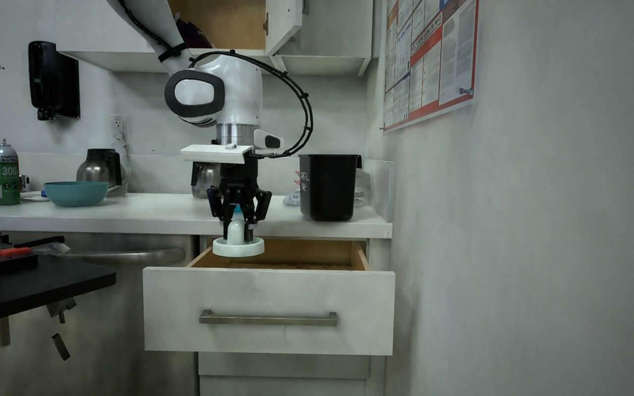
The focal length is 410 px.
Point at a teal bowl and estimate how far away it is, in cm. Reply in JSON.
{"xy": [94, 192], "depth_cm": 119.5}
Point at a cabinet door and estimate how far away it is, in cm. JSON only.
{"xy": [285, 14], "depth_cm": 104.8}
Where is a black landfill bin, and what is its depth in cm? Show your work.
Pixel: (326, 184)
Edges: (330, 154), (330, 221)
Apparent size = 221 − 154 = 67 px
Actual size ≈ 16.4 cm
Distance from the camera = focal length × actual size ÷ apparent size = 410 × 16.4 ÷ 67 = 100.4 cm
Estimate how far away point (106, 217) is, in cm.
102.2
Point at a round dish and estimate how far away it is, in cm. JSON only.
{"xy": [236, 238], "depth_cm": 79.8}
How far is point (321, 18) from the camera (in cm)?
126.4
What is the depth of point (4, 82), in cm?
161.3
